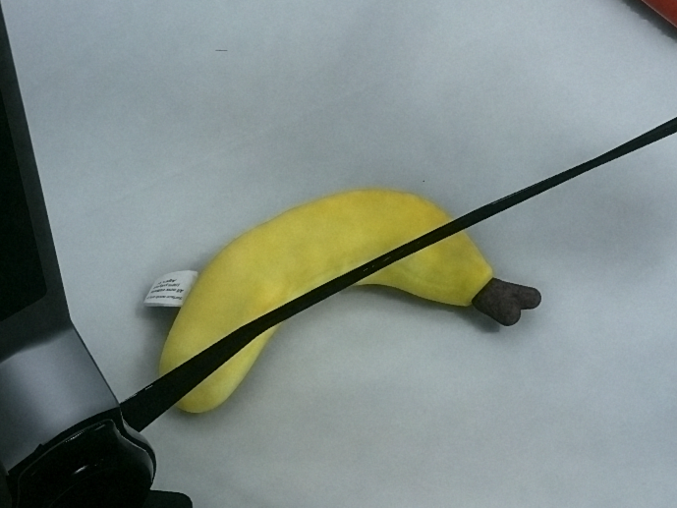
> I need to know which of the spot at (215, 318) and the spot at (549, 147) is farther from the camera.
the spot at (549, 147)
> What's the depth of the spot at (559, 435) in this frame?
79.6 cm
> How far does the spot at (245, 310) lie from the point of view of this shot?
79.1 cm
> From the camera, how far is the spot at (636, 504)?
77.4 cm
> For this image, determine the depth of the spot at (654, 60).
95.0 cm
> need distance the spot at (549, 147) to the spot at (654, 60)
9.4 cm
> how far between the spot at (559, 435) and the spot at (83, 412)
32.7 cm
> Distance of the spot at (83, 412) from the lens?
52.9 cm
